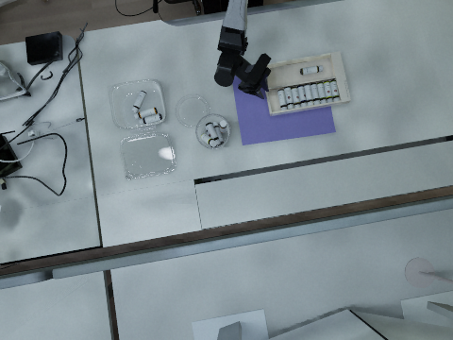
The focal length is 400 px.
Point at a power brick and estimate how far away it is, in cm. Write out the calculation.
Position in the image: (42, 42)
Endpoints: (26, 51), (62, 45)
Size in the image = sqrt((62 - 26)^2 + (51 - 45)^2) = 36 px
Physical size ≈ 12.3 cm
Distance = focal length * physical size / size in the image = 400 * 12.3 / 36 = 136.7 cm
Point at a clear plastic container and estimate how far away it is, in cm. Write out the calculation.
Position in the image: (148, 152)
Endpoints: (120, 159), (174, 150)
Size in the image = sqrt((174 - 120)^2 + (159 - 150)^2) = 55 px
Physical size ≈ 18.1 cm
Distance = focal length * physical size / size in the image = 400 * 18.1 / 55 = 131.6 cm
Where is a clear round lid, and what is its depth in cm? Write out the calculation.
Position in the image: (187, 118)
Endpoints: (178, 122), (204, 97)
Size in the image = sqrt((204 - 178)^2 + (122 - 97)^2) = 36 px
Physical size ≈ 12.5 cm
Distance = focal length * physical size / size in the image = 400 * 12.5 / 36 = 138.9 cm
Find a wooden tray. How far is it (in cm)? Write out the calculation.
Position in the image: (331, 70)
Endpoints: (301, 57), (310, 109)
Size in the image = sqrt((310 - 301)^2 + (109 - 57)^2) = 53 px
Physical size ≈ 18.9 cm
Distance = focal length * physical size / size in the image = 400 * 18.9 / 53 = 142.6 cm
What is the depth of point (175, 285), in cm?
131.2
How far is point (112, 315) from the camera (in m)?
1.986
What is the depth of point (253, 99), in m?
1.398
